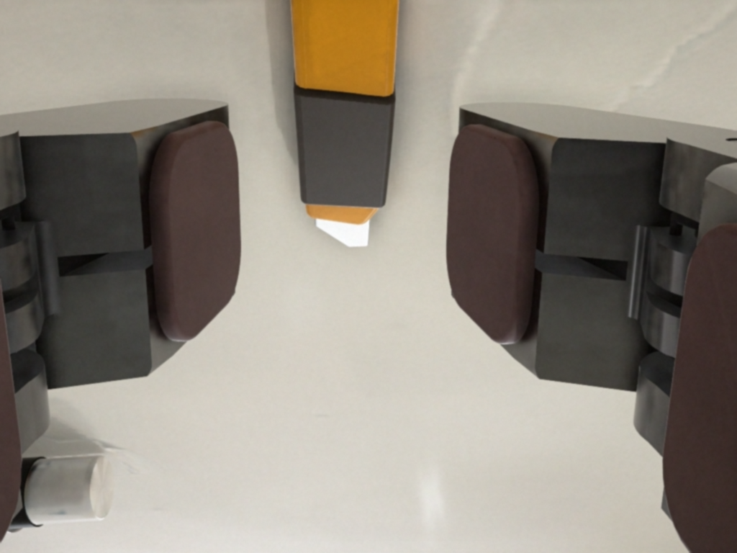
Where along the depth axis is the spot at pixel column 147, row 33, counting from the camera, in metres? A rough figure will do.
Approximately 0.15 metres.
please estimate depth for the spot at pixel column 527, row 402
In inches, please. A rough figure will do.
The camera is 12 inches from the spot at pixel column 527, row 402.
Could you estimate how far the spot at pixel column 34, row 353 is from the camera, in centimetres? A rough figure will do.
Estimated at 10 centimetres.
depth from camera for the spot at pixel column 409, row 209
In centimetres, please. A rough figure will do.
The spot at pixel column 409, row 209 sits about 20 centimetres away.
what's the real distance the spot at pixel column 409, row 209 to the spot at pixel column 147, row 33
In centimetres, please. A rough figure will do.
Straight line: 7 centimetres.
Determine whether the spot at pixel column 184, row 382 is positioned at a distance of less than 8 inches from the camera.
no
